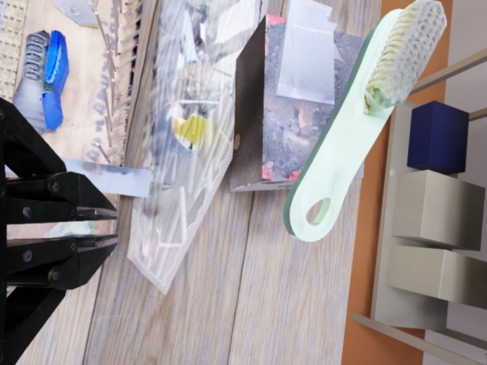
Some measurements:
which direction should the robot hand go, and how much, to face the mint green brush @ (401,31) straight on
right: 18.6 cm; up: 12.6 cm
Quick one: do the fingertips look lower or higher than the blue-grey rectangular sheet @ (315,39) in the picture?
lower
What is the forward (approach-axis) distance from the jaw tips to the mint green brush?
4.0 cm
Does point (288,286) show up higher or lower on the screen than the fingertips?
lower
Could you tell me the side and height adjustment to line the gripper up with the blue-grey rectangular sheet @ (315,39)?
right: 13.2 cm; up: 12.3 cm
